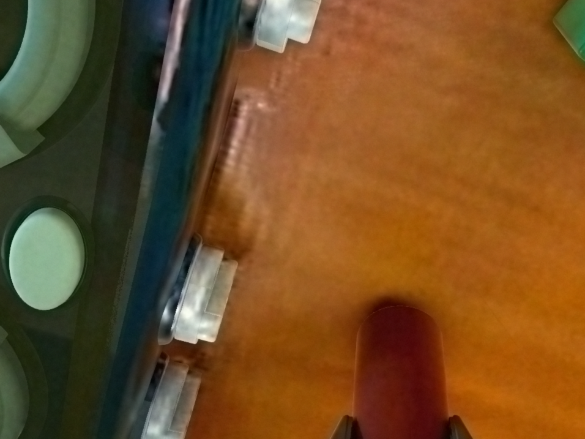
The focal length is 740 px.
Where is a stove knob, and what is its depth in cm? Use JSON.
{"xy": [209, 296], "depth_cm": 20.4}
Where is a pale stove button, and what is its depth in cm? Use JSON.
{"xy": [53, 257], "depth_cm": 17.7}
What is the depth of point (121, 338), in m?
0.193
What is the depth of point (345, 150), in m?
0.213
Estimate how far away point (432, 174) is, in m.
0.218
